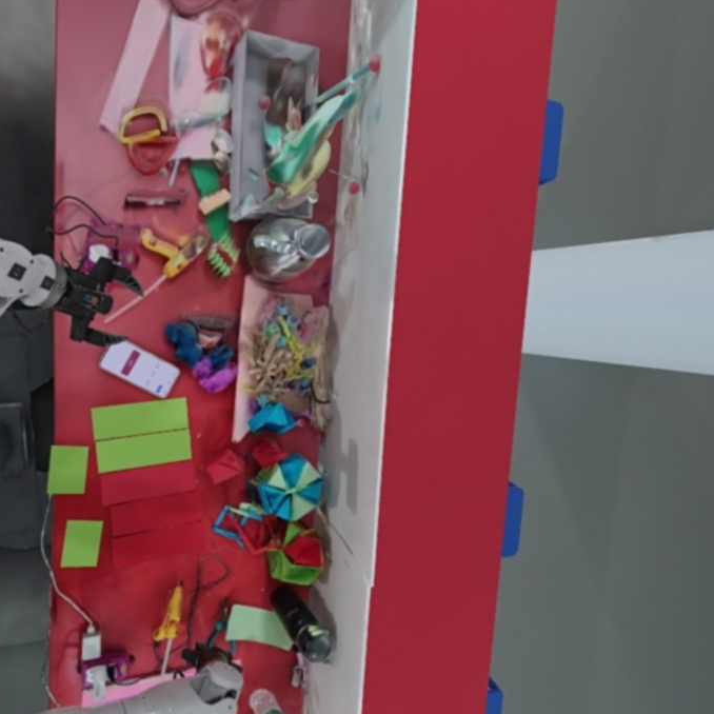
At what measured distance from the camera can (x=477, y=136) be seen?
5.064 ft

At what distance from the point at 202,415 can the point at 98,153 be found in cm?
62.1

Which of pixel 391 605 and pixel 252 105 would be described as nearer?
pixel 252 105

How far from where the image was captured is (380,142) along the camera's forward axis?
1.057m

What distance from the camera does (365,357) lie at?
3.595 ft

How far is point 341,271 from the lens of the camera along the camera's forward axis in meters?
1.279

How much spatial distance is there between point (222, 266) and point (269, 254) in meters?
0.126

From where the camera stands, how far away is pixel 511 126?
1.596m

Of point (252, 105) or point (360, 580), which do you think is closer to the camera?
point (360, 580)

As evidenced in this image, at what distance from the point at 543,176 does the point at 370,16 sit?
110.9 centimetres

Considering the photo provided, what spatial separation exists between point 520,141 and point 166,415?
125.9 centimetres

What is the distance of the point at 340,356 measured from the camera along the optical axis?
1265 mm

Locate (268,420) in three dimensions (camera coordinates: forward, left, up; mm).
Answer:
(1221, 211, -149)

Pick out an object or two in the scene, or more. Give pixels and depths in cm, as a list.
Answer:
- shiny silver container (290, 232): 110.6 cm
- scissors (154, 137): 112.5 cm
- blue origami lantern (292, 476): 127.2 cm

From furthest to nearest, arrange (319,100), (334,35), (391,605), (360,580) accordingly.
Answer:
(391,605), (334,35), (319,100), (360,580)

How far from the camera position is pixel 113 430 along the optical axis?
1.149 meters

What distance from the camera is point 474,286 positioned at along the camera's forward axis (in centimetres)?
159.0

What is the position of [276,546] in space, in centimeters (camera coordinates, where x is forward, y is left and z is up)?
(127.6, 20.0, -46.3)
